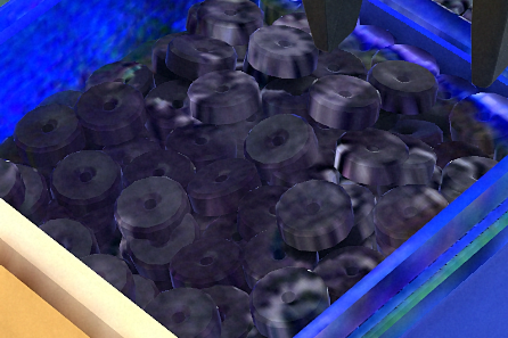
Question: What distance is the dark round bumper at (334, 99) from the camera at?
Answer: 0.48 m

